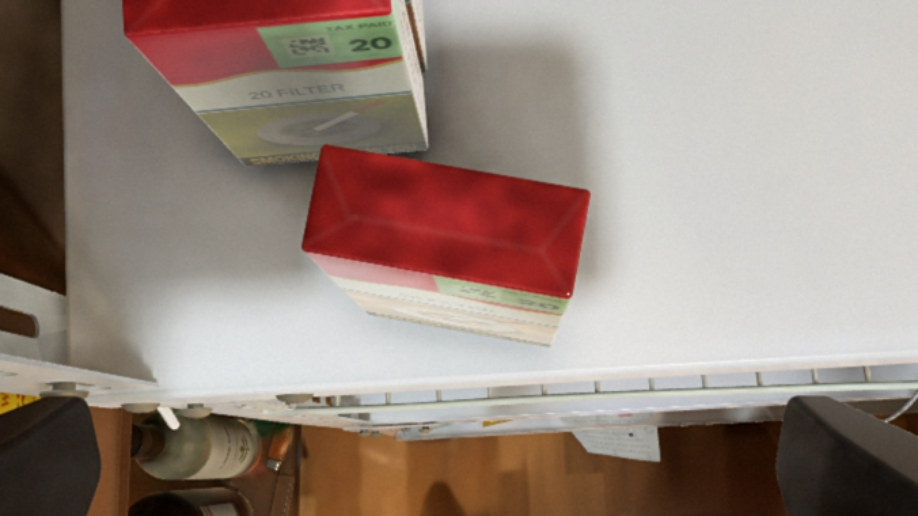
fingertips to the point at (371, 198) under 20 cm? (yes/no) yes
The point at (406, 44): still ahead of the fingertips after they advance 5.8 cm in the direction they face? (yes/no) yes
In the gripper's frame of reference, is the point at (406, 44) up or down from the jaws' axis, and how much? 2.7 cm up
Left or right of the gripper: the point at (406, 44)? left
